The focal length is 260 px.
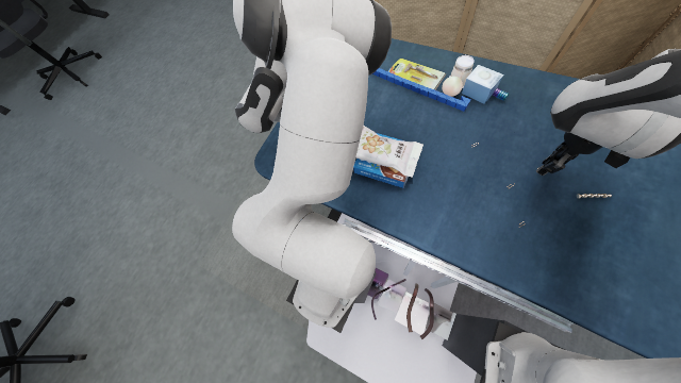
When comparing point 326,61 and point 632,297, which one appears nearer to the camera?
point 326,61

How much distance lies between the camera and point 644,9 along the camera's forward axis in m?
1.123

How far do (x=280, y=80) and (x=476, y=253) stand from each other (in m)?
0.647

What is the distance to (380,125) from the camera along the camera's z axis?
3.009ft

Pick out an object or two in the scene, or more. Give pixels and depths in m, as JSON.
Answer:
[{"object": "night light box", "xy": [487, 83], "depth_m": 0.831}, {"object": "blue snake puzzle", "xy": [401, 81], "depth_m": 0.946}, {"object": "yellow razor package", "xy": [431, 80], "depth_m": 0.952}]

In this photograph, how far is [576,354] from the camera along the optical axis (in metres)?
0.440

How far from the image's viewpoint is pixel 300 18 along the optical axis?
30.9cm

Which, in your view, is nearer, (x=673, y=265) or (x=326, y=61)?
(x=326, y=61)

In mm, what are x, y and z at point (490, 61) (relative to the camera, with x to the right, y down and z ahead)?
(537, -469, 948)

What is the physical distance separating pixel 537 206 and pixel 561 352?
390 mm

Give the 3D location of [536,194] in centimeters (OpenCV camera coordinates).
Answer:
(55.3, 0.7, 74.3)

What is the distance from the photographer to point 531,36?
126.9 cm

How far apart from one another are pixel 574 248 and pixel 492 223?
0.639ft

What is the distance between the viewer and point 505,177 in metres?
0.775

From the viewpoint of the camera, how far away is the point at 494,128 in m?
0.843

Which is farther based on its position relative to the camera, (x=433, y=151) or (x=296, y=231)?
(x=433, y=151)

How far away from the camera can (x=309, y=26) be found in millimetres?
315

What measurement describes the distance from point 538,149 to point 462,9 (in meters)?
0.983
